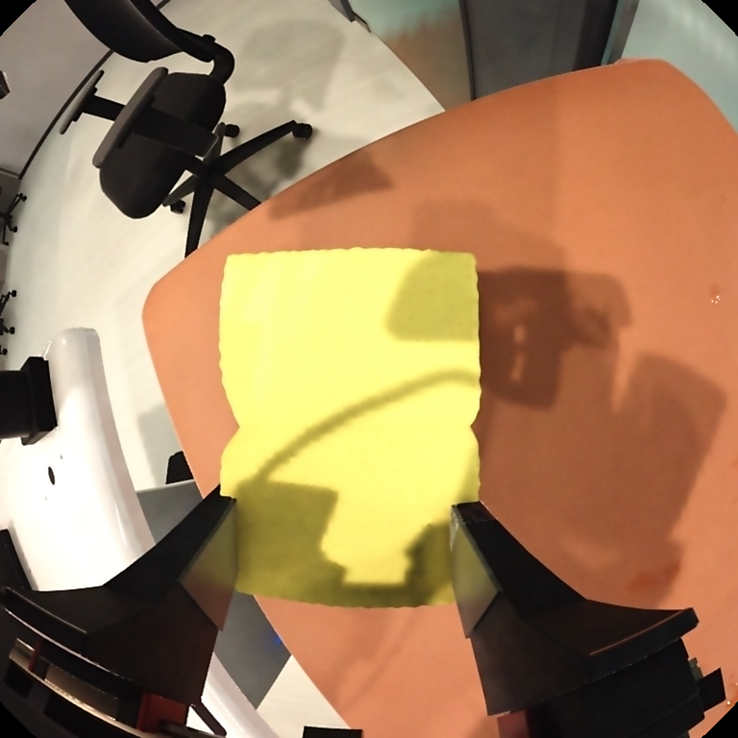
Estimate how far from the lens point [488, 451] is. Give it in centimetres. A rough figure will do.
Around 15 cm
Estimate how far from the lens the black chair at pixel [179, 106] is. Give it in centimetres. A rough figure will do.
Around 56 cm
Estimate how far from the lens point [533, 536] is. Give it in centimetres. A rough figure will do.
Around 15 cm
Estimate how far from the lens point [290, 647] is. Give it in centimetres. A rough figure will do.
Around 19 cm
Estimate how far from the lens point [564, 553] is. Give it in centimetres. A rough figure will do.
Around 14 cm
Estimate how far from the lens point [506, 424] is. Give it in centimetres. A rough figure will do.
Around 15 cm
